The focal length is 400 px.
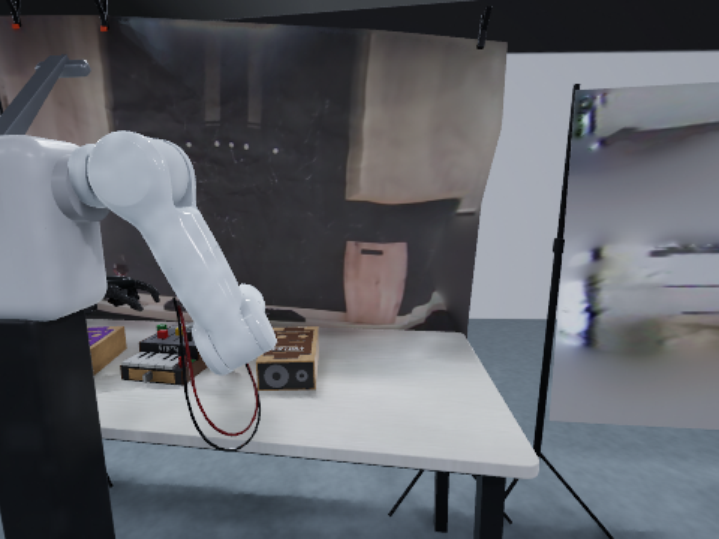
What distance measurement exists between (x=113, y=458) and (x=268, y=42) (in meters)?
1.980

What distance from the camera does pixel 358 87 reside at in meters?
1.395

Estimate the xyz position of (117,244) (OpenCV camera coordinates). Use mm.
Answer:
(-991, -102, 1579)

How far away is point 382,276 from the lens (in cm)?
150.7

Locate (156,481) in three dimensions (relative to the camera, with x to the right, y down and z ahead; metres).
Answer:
(-0.900, 0.939, 1.722)

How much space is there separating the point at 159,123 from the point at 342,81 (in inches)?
27.94

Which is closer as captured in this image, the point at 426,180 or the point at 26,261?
the point at 26,261

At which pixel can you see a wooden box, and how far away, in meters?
(104, 348), 1.138 meters

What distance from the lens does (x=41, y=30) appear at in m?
1.451

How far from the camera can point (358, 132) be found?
1.421 meters

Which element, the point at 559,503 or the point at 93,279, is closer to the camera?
the point at 93,279

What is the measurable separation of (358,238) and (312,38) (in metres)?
0.711

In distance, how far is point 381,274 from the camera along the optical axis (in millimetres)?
1506

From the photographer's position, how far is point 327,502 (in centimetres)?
163.3

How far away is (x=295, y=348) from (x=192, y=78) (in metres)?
1.078

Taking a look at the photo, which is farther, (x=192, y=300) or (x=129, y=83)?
(x=129, y=83)

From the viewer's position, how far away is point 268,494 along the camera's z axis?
1.664 metres

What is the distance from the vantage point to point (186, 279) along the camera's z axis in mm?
573
